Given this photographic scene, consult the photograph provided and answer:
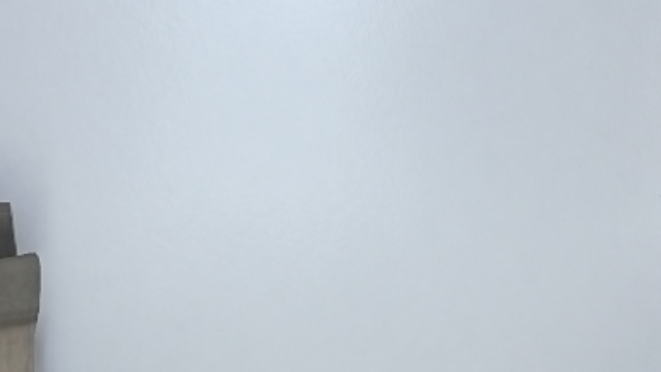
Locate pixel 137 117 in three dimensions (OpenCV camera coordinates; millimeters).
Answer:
(-52, -19, 267)

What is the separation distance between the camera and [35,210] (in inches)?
9.67

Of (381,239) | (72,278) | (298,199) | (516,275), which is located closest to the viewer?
(72,278)

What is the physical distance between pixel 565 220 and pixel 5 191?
0.22 m

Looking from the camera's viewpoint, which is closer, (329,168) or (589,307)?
(329,168)

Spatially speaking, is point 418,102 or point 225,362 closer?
point 225,362

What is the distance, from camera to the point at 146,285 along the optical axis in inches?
10.41

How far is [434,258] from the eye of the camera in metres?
0.34

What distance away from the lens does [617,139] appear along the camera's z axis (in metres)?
0.41

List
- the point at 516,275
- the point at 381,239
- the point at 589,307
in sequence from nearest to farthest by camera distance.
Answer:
1. the point at 381,239
2. the point at 516,275
3. the point at 589,307

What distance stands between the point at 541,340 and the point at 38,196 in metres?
0.20

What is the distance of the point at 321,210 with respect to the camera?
1.004 ft

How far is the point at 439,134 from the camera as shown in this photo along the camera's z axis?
0.34 meters

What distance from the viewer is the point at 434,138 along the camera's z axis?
0.34 metres

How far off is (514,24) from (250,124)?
0.433 feet

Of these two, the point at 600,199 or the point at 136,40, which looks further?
the point at 600,199

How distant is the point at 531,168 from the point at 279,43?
0.404ft

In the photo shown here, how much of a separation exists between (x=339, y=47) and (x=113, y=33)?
0.264ft

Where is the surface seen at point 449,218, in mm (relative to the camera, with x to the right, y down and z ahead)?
(41, 11, 343)

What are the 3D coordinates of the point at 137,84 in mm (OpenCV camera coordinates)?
(-52, -27, 268)

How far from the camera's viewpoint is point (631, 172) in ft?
1.37

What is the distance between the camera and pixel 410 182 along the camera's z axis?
332 mm

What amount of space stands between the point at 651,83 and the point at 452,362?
0.17 meters
